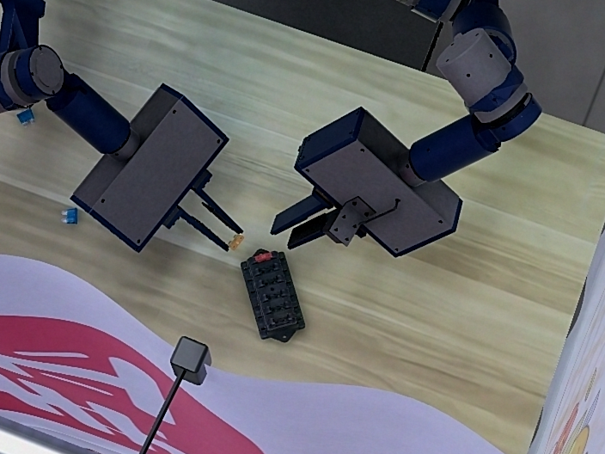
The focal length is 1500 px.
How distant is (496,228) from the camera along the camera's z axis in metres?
1.742

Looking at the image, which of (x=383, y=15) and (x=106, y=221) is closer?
(x=106, y=221)

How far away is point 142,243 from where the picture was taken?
1.558 meters

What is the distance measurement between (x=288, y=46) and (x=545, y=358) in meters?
0.485

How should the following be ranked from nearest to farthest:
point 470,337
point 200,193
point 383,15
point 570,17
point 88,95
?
1. point 88,95
2. point 200,193
3. point 470,337
4. point 383,15
5. point 570,17

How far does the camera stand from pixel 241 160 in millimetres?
1769

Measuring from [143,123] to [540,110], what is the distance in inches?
16.12

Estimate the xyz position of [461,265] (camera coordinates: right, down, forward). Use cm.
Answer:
(18.3, 4.4, 172.8)

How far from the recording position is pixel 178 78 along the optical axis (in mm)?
1802

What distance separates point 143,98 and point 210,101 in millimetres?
81

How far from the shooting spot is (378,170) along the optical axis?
1459 mm

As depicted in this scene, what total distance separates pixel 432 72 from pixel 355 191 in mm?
1165

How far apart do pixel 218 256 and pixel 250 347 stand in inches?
4.52

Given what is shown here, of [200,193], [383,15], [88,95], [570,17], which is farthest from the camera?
[570,17]

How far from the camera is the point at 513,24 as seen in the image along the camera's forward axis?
2.646 m

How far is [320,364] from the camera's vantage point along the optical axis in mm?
1691

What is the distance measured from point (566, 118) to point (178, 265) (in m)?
1.075

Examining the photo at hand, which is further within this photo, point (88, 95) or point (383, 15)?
point (383, 15)

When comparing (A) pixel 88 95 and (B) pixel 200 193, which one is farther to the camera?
(B) pixel 200 193

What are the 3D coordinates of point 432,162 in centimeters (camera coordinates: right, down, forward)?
(12.4, -6.1, 143.5)

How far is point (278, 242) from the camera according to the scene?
173.7 cm

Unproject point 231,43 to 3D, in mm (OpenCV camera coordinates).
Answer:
(-86, -222, 1816)

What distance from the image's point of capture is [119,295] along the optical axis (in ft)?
5.631
